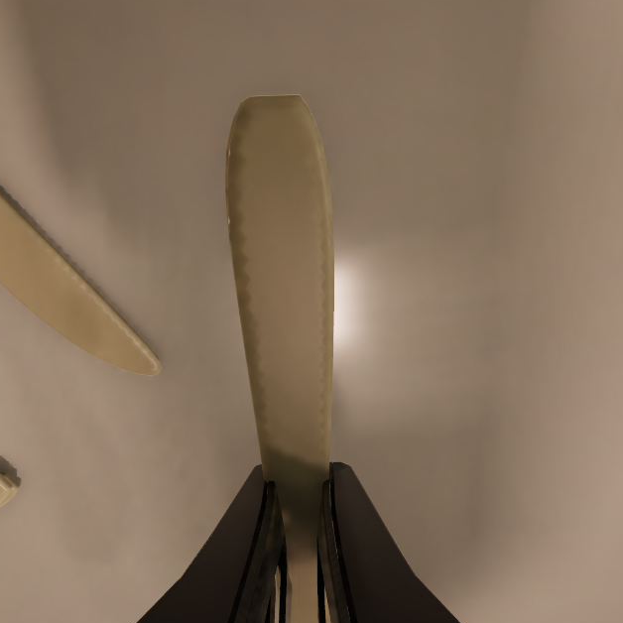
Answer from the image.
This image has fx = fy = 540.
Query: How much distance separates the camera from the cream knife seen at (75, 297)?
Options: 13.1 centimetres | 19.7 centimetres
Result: 13.1 centimetres
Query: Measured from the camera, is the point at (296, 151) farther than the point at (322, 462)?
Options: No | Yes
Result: No
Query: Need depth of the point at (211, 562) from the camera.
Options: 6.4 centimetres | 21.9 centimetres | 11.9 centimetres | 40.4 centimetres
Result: 6.4 centimetres
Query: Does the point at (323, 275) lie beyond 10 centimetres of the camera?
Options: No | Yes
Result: No
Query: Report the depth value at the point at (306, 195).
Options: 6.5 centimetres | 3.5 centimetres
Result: 6.5 centimetres
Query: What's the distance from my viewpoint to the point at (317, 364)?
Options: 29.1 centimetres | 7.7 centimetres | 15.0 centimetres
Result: 7.7 centimetres
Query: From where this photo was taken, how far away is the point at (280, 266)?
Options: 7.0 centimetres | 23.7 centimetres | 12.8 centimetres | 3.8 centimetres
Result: 7.0 centimetres
